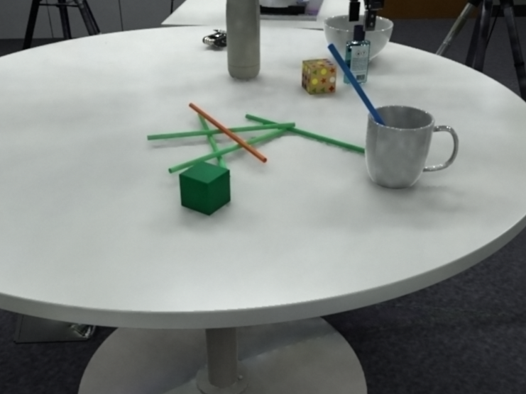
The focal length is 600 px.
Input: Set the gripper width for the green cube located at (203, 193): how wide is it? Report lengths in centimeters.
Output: 6.8 cm
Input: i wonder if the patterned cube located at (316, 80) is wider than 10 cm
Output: no
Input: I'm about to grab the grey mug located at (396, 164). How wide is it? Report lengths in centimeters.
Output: 12.9 cm
